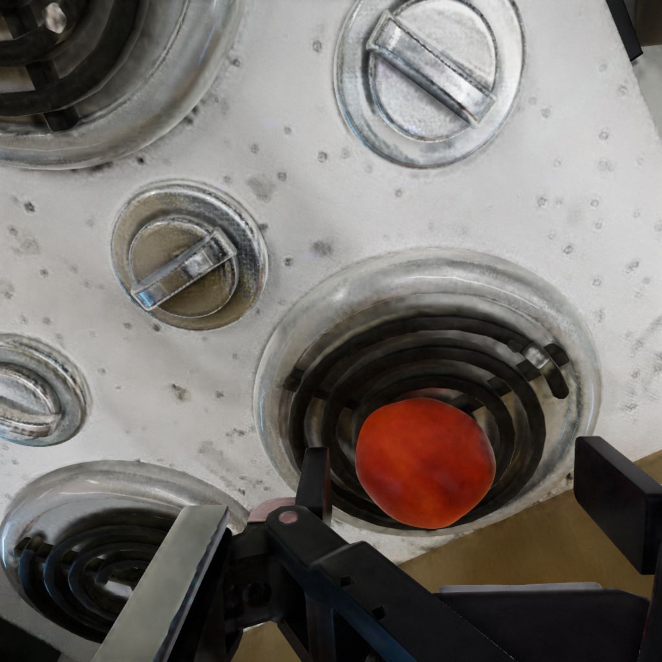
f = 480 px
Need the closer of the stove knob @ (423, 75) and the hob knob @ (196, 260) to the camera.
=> the stove knob
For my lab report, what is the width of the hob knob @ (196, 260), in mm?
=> approximately 35mm
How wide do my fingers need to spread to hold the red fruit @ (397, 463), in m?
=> approximately 0.042m
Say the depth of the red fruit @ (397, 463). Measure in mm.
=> approximately 142mm
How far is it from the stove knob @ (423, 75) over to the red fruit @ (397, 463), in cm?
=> approximately 10.5cm
